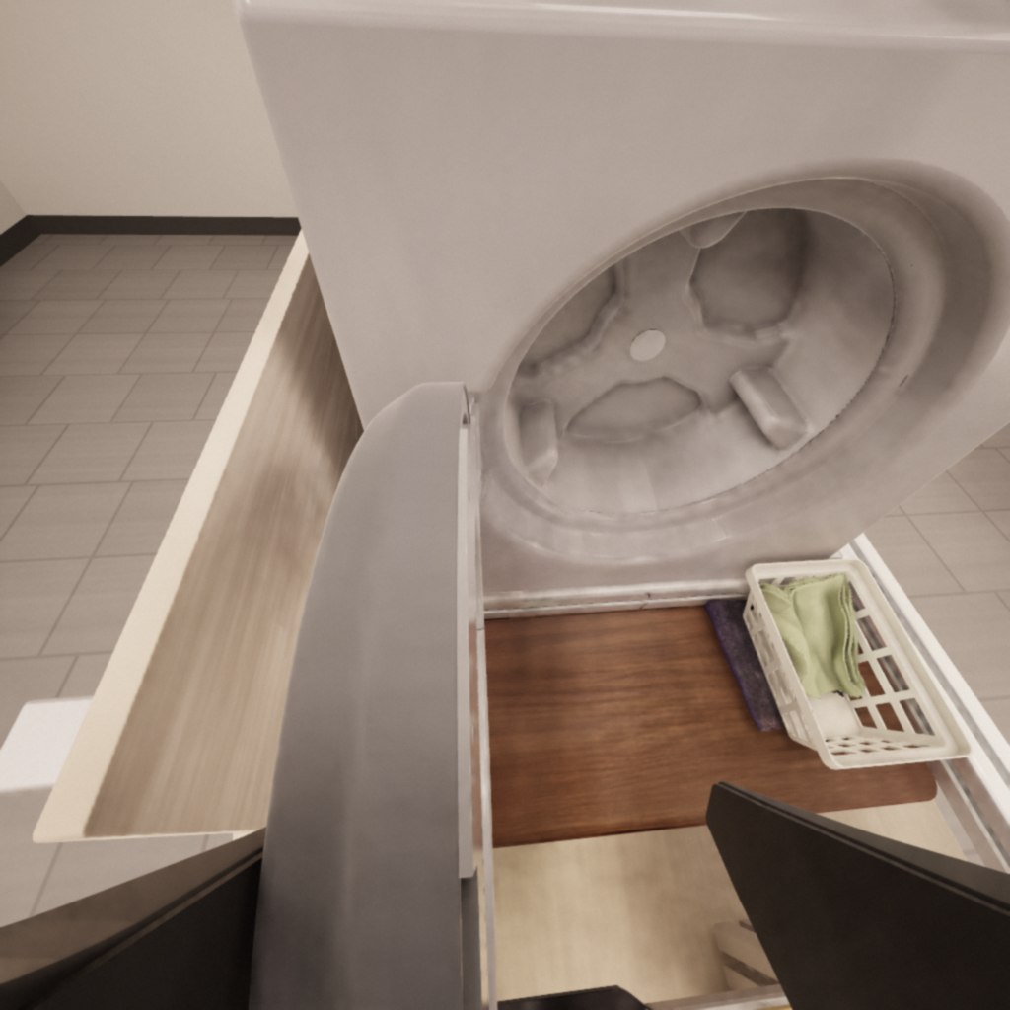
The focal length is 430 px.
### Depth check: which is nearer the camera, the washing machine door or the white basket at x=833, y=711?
washing machine door

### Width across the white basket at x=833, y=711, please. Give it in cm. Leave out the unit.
11.0

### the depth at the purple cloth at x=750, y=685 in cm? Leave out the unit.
36.0

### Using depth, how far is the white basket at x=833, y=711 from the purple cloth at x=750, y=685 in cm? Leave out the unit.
6.7

